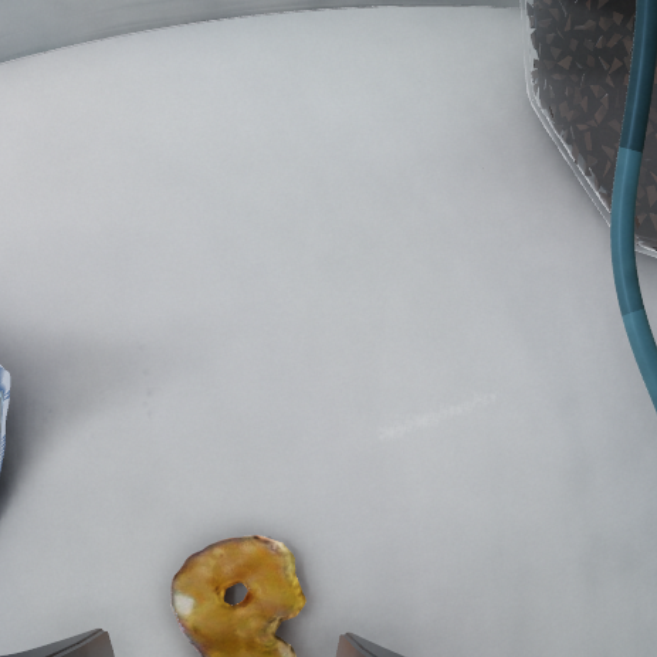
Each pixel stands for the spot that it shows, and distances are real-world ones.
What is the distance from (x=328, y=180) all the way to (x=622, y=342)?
0.466 ft

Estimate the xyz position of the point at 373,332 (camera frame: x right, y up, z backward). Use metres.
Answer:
(0.016, -0.002, -0.184)

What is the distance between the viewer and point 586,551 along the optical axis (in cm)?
15.4

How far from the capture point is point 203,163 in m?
0.214

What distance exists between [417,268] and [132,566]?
144 millimetres

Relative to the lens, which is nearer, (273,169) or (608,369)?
(608,369)

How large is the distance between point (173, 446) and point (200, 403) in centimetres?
1.6

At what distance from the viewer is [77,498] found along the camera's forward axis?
0.465 feet

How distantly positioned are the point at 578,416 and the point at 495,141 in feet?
0.467

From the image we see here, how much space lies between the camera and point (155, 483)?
149mm

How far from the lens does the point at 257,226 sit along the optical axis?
0.200 m

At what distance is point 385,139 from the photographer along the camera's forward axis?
0.235 m

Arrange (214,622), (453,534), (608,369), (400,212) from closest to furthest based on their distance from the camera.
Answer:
(214,622) → (453,534) → (608,369) → (400,212)

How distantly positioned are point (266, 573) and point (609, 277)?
0.603 feet

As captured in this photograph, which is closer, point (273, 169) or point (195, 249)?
point (195, 249)

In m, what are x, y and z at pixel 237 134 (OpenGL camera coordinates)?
(-0.040, 0.088, -0.225)

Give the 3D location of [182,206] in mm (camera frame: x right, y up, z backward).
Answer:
(-58, 49, -201)

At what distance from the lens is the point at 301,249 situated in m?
0.198

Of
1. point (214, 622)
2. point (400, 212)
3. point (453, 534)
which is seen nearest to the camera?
point (214, 622)

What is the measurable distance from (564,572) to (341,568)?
0.075 m

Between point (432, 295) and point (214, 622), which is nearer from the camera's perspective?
point (214, 622)

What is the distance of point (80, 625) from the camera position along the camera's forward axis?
12.4 cm

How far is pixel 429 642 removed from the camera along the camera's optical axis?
0.448 feet
